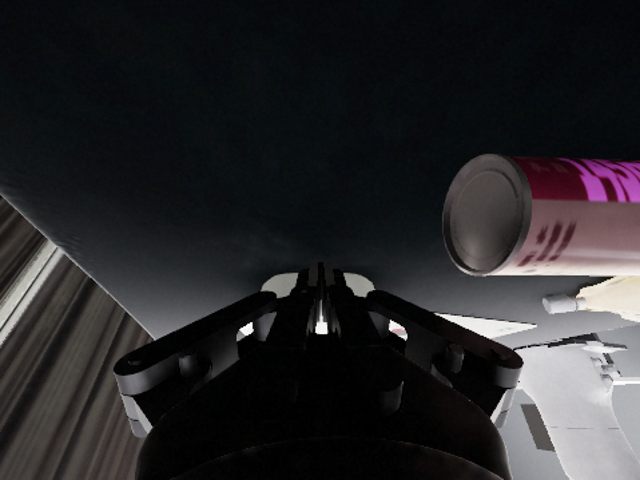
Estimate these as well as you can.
- i need the depth for point 468,206
(Unit: centimetres)
- About 11.3cm
- i need the depth for the drink can at 583,205
(Unit: centimetres)
- About 8.0cm
- Tell me if point 99,424 is farther away than point 501,387.
- Yes
- Can you tell if point 251,468 is closer to the camera than point 259,391?
- Yes
- Point 165,353 further away than point 47,453?
- No
